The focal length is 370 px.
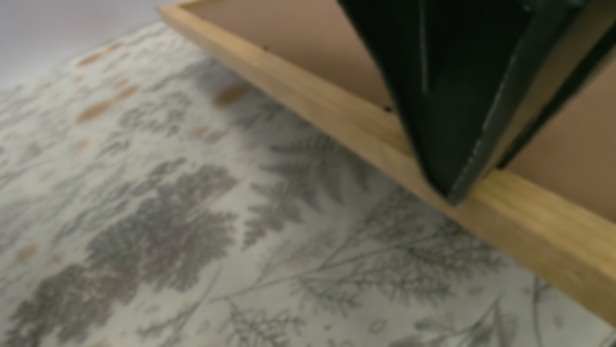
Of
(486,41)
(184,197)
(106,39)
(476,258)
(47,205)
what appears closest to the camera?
(486,41)

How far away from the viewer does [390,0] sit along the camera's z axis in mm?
81

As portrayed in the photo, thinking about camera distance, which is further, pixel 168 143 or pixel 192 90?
pixel 192 90

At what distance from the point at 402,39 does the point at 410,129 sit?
0.084 feet

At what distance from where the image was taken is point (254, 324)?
19.8 cm

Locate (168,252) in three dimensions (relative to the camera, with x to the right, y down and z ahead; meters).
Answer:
(-0.084, 0.048, 0.256)

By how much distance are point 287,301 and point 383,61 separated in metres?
0.146

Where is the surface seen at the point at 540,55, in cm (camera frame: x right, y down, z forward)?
(2.8, -1.4, 3.8)

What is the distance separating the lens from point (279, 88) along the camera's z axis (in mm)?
191

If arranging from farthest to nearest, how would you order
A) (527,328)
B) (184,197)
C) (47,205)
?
1. (47,205)
2. (184,197)
3. (527,328)

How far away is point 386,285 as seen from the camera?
0.596 ft

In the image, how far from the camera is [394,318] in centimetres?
17.0

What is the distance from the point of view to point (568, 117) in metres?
0.122

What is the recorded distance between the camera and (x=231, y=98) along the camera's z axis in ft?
1.215

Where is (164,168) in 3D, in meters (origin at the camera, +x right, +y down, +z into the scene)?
(-0.112, -0.006, 0.325)

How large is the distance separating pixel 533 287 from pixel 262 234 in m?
0.151

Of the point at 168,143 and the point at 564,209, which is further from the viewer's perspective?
the point at 168,143

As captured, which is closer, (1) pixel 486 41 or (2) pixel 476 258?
(1) pixel 486 41

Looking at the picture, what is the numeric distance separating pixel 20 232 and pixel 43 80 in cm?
36.4

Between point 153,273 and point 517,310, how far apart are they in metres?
0.206

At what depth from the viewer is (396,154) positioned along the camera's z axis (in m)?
0.123

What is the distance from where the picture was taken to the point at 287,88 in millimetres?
182

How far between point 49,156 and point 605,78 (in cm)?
46.9
